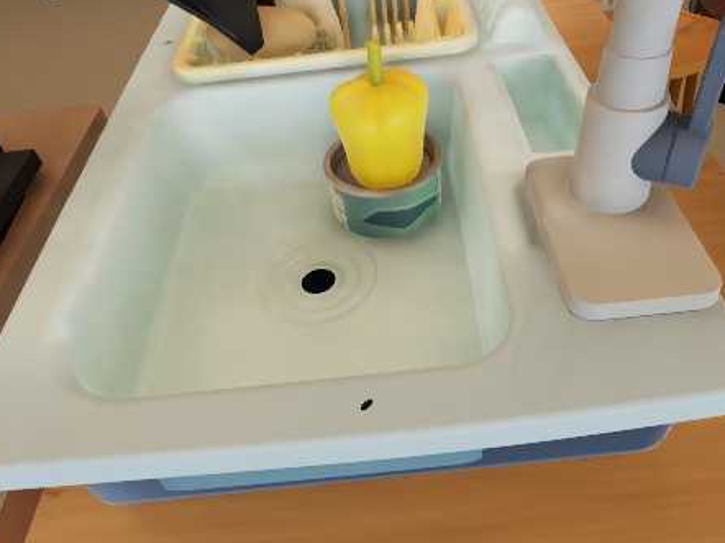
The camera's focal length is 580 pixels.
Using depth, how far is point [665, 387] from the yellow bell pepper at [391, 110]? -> 16.7 cm
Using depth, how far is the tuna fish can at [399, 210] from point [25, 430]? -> 18.9 cm
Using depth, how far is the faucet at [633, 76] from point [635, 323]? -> 8.1 cm
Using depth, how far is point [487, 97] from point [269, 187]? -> 14.5 cm
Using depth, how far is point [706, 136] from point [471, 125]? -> 11.7 cm
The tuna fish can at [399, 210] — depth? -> 30.5 cm
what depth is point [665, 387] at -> 17.0 cm
